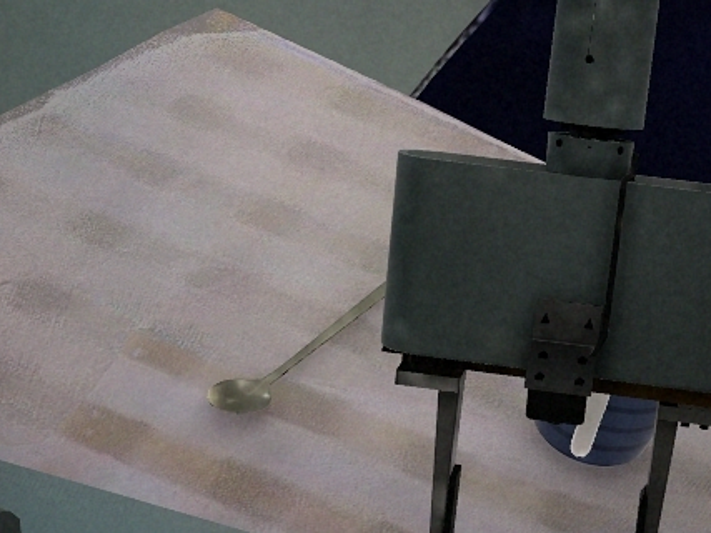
The real-world distance between the spoon @ (253, 395) and the surface at (428, 287) is approximately 215 millimetres.
When the spoon @ (253, 395) and the surface at (698, 307) are compared by distance to the camera, the closer is the surface at (698, 307).
The surface at (518, 363) lies at roughly 953 millimetres from the camera.
